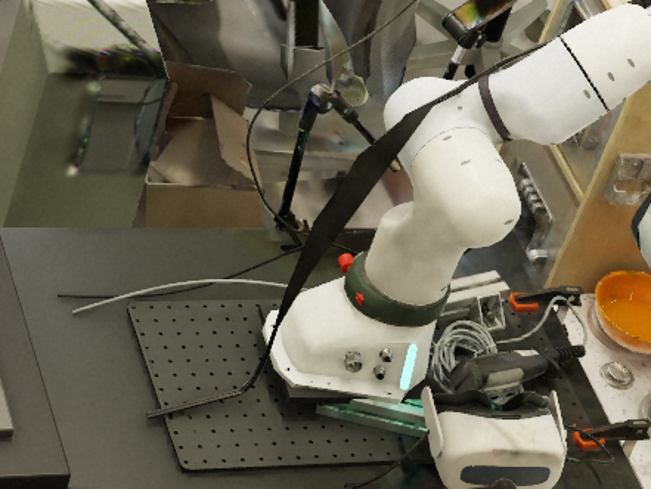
Prompt: Tell me if the spot at pixel (479,370) is beyond 4.6 m from the camera. Return a boolean.
Response: False

Prompt: Now find how far the black handheld controller at (517,365) is from the headset at (536,446).
Response: 0.27 m.

Prompt: What depth would a depth sensor at the camera report for the headset at (536,446)?
Response: 2.96 m.

Prompt: How far off is the spot at pixel (64,254) from whoever took this picture?
Response: 3.24 m.

Prompt: How far is the black handheld controller at (517,365) from where the picture was taken?
Response: 3.22 m.

